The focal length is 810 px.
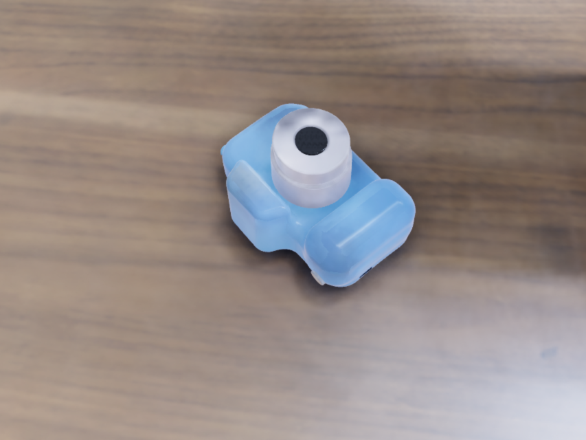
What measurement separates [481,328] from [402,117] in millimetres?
96

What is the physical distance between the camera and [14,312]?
0.989 ft

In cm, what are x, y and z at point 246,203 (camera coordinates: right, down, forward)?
(-1.7, -0.6, 28.7)

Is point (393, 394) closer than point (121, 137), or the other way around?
point (393, 394)

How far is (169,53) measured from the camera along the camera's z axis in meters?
0.356

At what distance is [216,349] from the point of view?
0.963ft

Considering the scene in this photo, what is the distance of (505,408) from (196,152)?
0.156 metres

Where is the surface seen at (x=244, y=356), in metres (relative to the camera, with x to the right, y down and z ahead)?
(-0.018, 0.049, 0.292)

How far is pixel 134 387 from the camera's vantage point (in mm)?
288

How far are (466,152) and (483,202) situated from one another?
24 mm

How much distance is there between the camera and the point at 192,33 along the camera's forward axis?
1.184 ft

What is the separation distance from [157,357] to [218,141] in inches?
3.69

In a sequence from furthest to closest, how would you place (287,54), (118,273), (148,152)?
(287,54), (148,152), (118,273)

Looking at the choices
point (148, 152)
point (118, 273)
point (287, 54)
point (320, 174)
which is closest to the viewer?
point (320, 174)

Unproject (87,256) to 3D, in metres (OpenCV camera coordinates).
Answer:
(-0.079, 0.014, 0.311)

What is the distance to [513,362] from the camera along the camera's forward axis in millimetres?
289

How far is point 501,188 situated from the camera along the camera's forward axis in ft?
1.056

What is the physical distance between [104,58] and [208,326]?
0.135 meters

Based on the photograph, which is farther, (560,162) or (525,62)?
(525,62)

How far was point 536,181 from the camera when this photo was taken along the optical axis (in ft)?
1.060

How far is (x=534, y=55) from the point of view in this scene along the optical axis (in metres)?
0.352

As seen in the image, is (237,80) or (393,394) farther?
(237,80)

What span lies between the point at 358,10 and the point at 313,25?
0.072 ft
